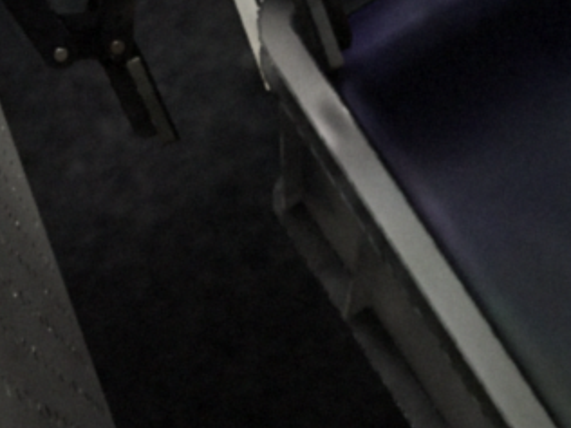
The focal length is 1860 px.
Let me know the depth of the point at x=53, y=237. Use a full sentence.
The point at x=53, y=237 is at a depth of 154 centimeters.
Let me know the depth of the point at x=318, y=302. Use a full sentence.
The point at x=318, y=302 is at a depth of 153 centimeters.
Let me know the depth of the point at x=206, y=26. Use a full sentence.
The point at x=206, y=26 is at a depth of 157 centimeters.
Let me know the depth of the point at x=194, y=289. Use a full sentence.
The point at x=194, y=289 is at a depth of 153 centimeters.
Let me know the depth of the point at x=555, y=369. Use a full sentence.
The point at x=555, y=369 is at a depth of 66 centimeters.
